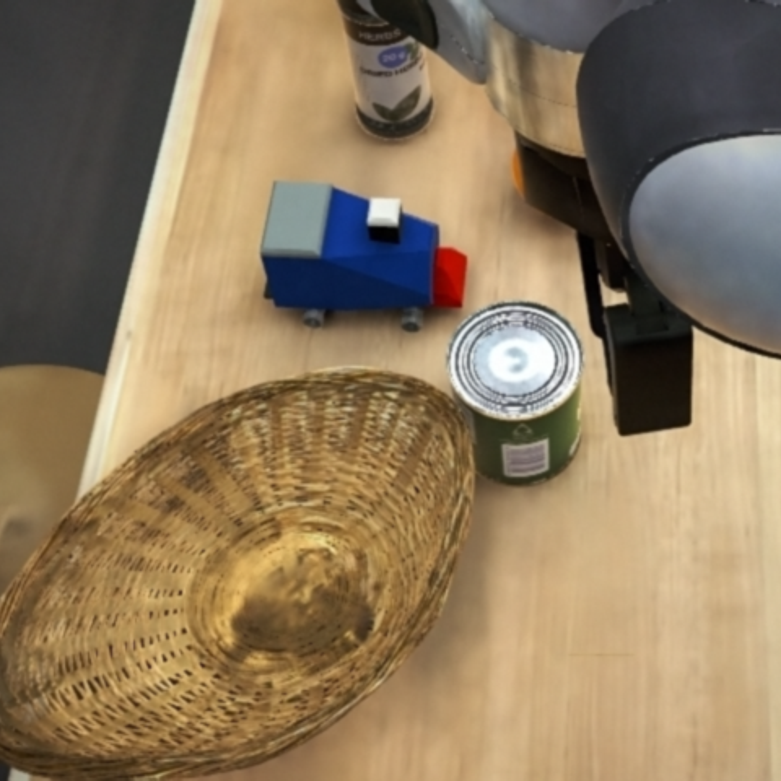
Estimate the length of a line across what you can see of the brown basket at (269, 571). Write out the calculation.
True span ≈ 25.8 cm
Edges: (9, 766), (460, 408)
Apparent span = √((460 - 9)² + (766 - 408)²) = 576 px
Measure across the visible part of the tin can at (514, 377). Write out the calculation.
True span ≈ 9.8 cm
Edges: (514, 301), (514, 487)
Apparent span = 487 - 301 = 186 px
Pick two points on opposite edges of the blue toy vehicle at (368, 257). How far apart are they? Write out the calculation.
True span ≈ 11.8 cm
Edges: (260, 252), (466, 262)
Apparent span = √((466 - 260)² + (262 - 252)²) = 206 px
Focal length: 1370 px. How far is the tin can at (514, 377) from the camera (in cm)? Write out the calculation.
Distance = focal length · true span / apparent span = 1370 · 9.8 / 186 = 72.2 cm
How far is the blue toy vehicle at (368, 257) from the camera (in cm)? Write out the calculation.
Distance = focal length · true span / apparent span = 1370 · 11.8 / 206 = 78.5 cm
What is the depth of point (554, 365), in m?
0.666
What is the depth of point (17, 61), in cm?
229.8
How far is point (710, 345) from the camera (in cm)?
75.2
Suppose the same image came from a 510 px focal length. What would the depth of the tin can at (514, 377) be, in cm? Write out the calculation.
Distance = focal length · true span / apparent span = 510 · 9.8 / 186 = 26.9 cm
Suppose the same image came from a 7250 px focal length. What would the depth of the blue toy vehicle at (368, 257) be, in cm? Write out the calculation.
Distance = focal length · true span / apparent span = 7250 · 11.8 / 206 = 415.3 cm
